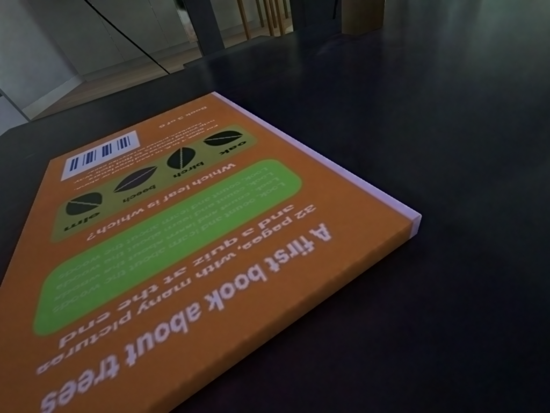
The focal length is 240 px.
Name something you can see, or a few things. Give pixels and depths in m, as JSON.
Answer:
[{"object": "orange book", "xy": [121, 263], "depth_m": 0.085}]

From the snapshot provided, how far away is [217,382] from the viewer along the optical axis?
6.1cm

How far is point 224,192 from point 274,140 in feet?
0.13

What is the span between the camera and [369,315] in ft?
0.21

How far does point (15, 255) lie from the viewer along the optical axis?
10.2 cm

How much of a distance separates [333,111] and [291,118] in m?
0.03

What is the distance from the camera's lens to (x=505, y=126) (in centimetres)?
10.6

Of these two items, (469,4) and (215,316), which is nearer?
(215,316)

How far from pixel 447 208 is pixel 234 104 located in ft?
0.47

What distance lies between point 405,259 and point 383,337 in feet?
0.08

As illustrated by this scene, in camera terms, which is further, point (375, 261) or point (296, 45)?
point (296, 45)

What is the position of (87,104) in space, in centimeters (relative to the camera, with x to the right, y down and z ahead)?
(-25.0, -13.7, 32.6)

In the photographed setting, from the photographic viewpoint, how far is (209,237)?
0.08 m

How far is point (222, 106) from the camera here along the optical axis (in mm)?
175

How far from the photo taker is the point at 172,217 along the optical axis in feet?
0.32

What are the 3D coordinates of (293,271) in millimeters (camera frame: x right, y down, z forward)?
(5, 18, 68)

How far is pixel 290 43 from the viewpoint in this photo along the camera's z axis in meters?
0.31
